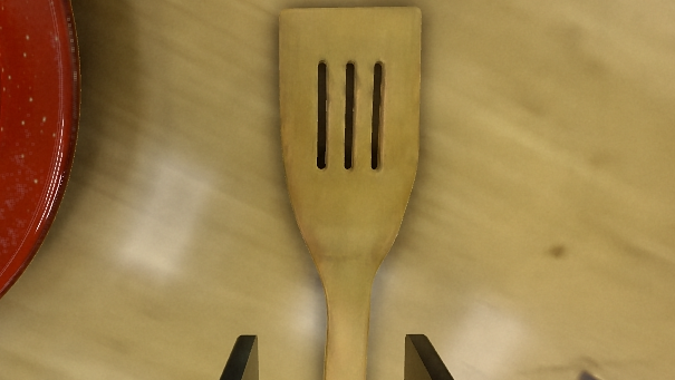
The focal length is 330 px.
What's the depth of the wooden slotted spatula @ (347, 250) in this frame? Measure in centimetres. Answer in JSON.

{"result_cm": 14.2}

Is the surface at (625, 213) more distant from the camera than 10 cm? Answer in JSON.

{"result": true}

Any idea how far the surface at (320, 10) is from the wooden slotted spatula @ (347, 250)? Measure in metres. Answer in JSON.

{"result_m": 0.100}

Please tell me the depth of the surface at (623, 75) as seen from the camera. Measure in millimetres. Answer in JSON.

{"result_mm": 155}

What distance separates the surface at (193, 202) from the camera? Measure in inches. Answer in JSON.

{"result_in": 5.7}

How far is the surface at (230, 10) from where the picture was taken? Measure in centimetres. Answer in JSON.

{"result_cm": 14.0}

